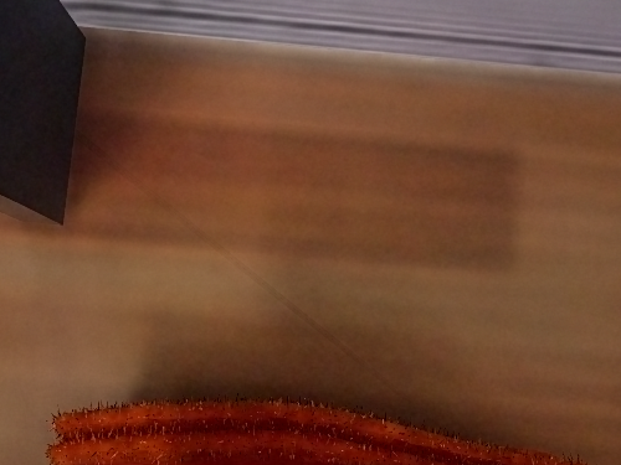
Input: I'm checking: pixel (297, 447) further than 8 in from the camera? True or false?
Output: False.
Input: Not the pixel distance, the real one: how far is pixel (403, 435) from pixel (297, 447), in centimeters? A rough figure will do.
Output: Approx. 2 cm.
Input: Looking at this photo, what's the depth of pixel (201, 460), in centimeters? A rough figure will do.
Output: Approx. 13 cm.
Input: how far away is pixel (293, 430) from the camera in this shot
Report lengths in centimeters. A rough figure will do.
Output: Approx. 14 cm.
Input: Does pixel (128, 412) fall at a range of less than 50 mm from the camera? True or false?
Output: False.
